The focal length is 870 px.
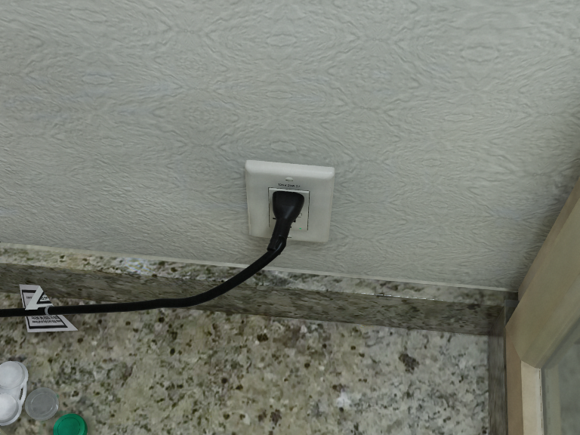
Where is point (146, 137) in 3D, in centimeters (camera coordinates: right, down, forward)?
(-11.2, -6.2, 67.5)

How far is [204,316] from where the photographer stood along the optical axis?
90.4cm

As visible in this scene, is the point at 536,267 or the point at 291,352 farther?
the point at 291,352

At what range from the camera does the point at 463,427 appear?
0.847 m

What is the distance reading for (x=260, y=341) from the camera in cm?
89.0

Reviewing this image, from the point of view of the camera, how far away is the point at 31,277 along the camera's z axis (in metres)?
0.875

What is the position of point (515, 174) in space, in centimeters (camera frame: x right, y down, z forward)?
(17.3, -3.3, 66.7)

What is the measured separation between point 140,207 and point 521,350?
0.353m

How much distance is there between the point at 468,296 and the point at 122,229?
335 mm

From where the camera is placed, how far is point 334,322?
90.1 cm

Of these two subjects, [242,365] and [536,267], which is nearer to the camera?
[536,267]

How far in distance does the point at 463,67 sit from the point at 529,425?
313 mm

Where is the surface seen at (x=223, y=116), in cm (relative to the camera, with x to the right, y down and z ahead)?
(-4.9, -7.4, 64.1)

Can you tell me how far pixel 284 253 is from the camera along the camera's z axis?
0.820 m

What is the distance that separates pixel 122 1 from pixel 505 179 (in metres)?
0.320

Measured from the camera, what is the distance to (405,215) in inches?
29.04

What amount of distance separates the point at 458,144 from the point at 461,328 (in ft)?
0.978

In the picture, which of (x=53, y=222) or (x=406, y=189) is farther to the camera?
(x=53, y=222)

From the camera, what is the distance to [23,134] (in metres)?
0.689

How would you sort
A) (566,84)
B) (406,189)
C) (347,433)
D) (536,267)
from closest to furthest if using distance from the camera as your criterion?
(566,84) → (406,189) → (536,267) → (347,433)

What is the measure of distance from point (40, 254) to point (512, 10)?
530 millimetres

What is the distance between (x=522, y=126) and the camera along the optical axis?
24.21 inches

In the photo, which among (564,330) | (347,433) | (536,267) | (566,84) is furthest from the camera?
(347,433)
